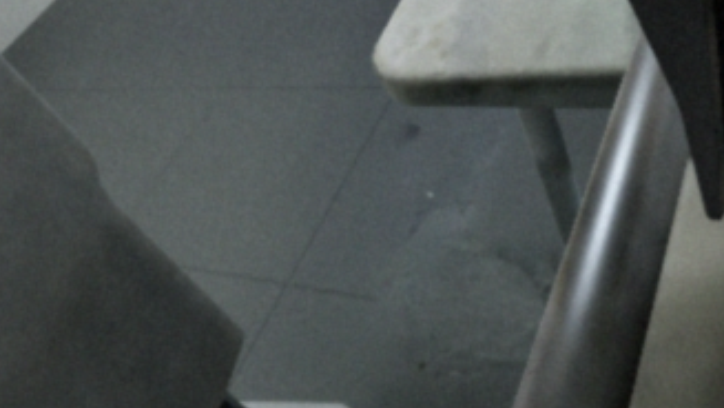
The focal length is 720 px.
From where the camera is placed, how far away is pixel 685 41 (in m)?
0.155

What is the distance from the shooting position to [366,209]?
1576mm

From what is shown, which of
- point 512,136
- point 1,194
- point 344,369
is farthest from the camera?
point 512,136

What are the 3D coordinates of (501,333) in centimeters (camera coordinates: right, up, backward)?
(24.2, -22.4, -123.2)

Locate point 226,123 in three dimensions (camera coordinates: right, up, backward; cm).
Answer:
(-37.0, 22.3, -203.3)

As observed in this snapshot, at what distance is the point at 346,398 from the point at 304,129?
799 millimetres

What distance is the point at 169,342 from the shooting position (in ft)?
1.063

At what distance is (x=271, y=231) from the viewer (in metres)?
1.658

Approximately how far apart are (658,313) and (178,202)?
1778 mm

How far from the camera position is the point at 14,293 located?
26.0cm

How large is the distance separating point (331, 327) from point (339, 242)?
0.210 metres

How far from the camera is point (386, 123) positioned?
1745 millimetres

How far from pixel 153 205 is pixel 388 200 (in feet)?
2.264

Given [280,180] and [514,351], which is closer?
[514,351]

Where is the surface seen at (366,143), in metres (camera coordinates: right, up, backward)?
(0.012, 0.145, -1.726)

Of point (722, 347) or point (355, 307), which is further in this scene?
point (355, 307)

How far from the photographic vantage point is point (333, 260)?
151.7cm

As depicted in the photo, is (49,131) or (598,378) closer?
(598,378)

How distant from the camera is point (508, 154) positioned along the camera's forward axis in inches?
59.37

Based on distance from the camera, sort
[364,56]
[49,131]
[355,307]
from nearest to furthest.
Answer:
1. [49,131]
2. [355,307]
3. [364,56]

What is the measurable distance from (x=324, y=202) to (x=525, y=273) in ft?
1.763

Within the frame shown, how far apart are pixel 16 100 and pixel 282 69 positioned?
1866 mm

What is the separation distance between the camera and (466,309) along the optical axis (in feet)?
4.254
